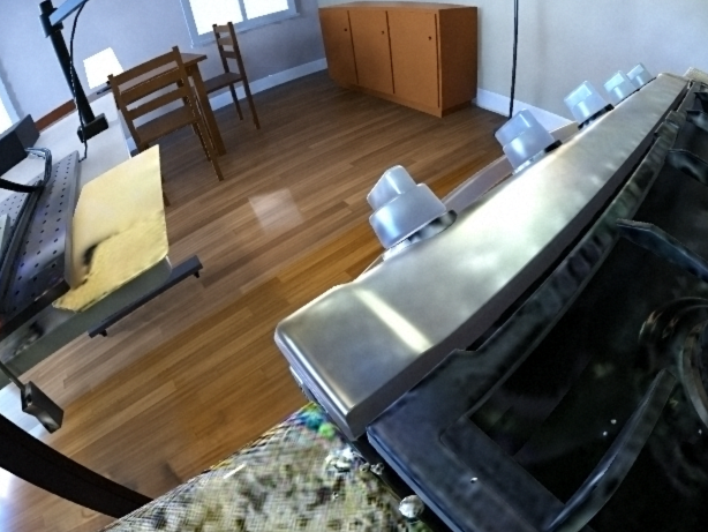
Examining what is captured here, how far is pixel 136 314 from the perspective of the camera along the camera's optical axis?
1423 millimetres

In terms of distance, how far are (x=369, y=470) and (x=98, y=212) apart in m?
0.382

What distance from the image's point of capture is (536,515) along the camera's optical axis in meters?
0.078

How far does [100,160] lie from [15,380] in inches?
15.26

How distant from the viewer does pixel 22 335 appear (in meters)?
0.217

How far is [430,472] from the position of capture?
0.092 m

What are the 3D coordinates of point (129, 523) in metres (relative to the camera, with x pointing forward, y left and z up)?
(0.101, 0.092, -0.106)

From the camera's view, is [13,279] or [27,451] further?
[27,451]

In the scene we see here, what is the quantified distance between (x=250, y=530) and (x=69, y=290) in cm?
26.2

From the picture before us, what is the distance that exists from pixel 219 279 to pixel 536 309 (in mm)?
1536

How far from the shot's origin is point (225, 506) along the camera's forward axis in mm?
108

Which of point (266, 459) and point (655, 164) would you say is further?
point (655, 164)

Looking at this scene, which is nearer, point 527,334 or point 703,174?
point 527,334

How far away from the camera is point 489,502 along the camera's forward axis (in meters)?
0.082

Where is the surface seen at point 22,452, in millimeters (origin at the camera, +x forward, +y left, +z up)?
(350, 537, -304)

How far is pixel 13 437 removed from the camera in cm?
33.6

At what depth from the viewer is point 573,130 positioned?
1.502 ft
